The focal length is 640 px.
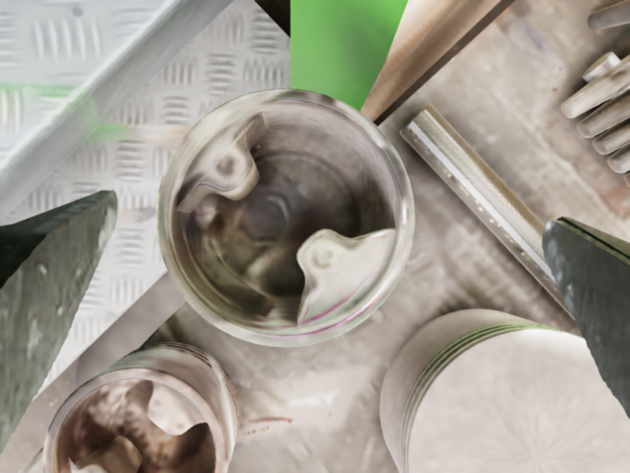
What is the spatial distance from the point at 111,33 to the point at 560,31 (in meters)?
0.23

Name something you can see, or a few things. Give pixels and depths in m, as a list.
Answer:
- piston (282, 185): 0.244 m

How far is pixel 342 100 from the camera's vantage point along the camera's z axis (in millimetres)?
385

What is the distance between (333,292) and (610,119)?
12.1 cm

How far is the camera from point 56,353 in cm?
9.9

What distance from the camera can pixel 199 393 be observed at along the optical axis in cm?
19.8

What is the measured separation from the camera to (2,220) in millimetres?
553

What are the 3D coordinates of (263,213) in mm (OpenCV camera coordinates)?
(-20, -9, 244)

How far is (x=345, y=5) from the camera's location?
25.3cm

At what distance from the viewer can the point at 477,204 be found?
0.24 m

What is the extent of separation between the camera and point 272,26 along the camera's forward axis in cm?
53.8

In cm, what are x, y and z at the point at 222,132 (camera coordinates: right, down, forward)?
(-2.9, -3.3, 20.1)

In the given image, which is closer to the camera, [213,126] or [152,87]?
[213,126]

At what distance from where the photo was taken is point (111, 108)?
50.2 centimetres

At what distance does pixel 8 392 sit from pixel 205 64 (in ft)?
1.61

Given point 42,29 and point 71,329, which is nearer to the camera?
point 42,29

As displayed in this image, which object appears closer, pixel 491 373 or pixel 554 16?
pixel 491 373

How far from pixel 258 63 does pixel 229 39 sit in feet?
0.10
